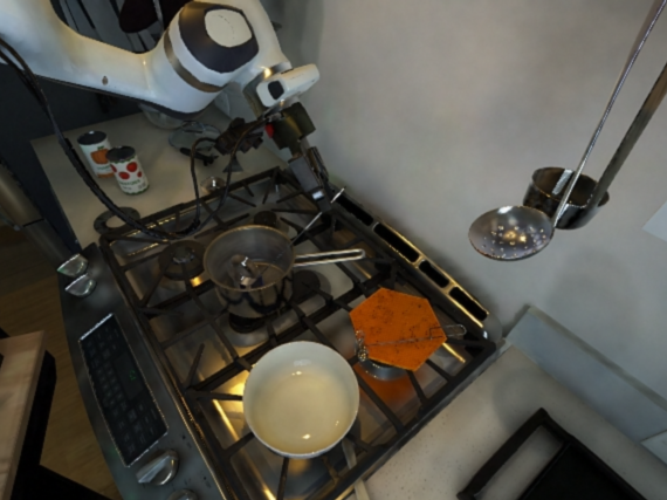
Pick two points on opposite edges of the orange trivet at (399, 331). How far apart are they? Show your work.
True size ≈ 17.9 cm
Edges: (376, 291), (420, 366)
Apparent size = √((420 - 376)² + (366 - 291)²) = 87 px
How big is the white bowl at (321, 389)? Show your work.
True size ≈ 18.0 cm
Edges: (259, 440), (342, 357)
Apparent size = √((342 - 259)² + (440 - 357)²) = 117 px
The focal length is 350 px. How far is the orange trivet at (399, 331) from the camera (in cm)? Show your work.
Distance from the camera = focal length · true size / apparent size = 350 · 17.9 / 87 = 72.0 cm
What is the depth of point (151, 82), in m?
0.505
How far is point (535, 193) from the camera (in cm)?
37.4
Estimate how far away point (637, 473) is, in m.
0.579
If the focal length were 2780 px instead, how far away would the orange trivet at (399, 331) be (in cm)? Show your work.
Distance from the camera = focal length · true size / apparent size = 2780 · 17.9 / 87 = 572.0 cm
